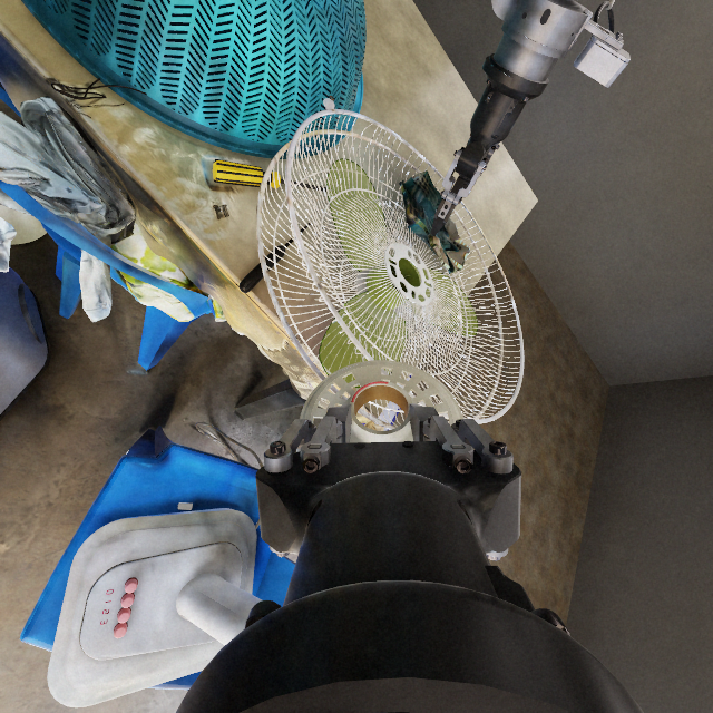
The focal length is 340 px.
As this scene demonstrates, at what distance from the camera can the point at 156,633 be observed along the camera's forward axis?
0.495 meters

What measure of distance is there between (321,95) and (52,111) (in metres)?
0.299

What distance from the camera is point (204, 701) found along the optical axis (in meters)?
0.037

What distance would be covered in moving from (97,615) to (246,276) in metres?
0.512

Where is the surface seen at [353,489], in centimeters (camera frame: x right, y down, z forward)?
(-0.1, 3.4, 8.6)

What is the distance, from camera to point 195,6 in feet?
1.091

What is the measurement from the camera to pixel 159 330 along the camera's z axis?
0.773 meters

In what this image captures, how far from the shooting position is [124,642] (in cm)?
47.4

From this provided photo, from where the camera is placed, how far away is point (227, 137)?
42.4 centimetres

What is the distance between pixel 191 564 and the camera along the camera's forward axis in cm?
53.6

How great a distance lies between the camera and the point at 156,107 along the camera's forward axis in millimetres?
387

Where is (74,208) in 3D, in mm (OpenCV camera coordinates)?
(-286, -149, 339)

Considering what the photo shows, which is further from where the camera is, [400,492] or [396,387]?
[396,387]

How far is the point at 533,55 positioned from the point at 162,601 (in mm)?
830

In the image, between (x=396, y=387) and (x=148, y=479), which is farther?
(x=148, y=479)

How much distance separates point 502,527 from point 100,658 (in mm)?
641

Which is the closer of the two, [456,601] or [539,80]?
[456,601]
